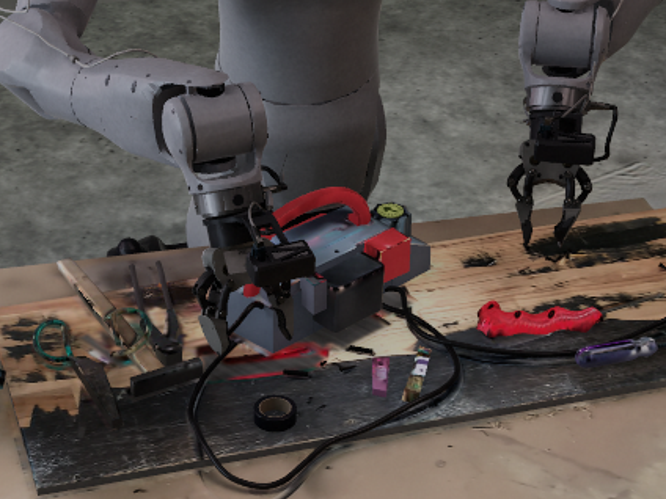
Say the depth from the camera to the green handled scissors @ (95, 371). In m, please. 2.09
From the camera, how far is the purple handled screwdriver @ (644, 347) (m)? 2.15
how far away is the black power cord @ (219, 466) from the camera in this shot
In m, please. 1.94
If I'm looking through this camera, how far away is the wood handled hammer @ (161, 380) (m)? 2.08
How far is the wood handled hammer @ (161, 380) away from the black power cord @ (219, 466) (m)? 0.18
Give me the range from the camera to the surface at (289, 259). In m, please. 1.92
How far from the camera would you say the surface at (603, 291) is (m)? 2.28
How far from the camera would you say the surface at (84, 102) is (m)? 2.09
